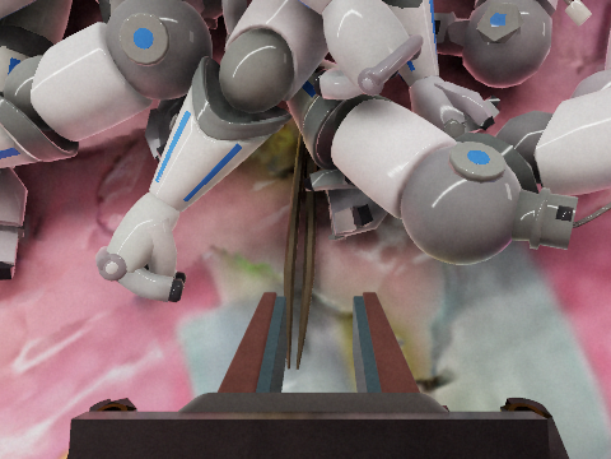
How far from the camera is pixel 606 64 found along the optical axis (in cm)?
19.9

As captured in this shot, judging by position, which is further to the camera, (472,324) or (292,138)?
(292,138)

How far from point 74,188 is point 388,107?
13.5cm

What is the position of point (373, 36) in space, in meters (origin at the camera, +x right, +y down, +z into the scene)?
(0.019, -0.053, 0.138)

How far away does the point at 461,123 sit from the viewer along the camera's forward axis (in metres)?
0.182

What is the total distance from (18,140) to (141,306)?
73 millimetres

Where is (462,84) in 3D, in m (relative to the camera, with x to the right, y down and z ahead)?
(0.068, -0.063, 0.216)

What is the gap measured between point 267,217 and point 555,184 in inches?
4.20

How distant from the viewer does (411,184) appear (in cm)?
14.5

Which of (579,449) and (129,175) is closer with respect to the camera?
(579,449)

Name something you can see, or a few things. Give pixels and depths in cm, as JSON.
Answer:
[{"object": "tweezers", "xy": [288, 282], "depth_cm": 19.3}]

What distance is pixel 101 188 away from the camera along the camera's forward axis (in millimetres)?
211

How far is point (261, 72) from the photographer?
0.504 ft

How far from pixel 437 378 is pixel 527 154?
88 millimetres

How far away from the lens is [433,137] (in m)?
0.149

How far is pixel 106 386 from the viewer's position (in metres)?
0.192

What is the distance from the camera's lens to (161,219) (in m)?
0.156

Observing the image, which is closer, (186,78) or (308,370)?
(186,78)
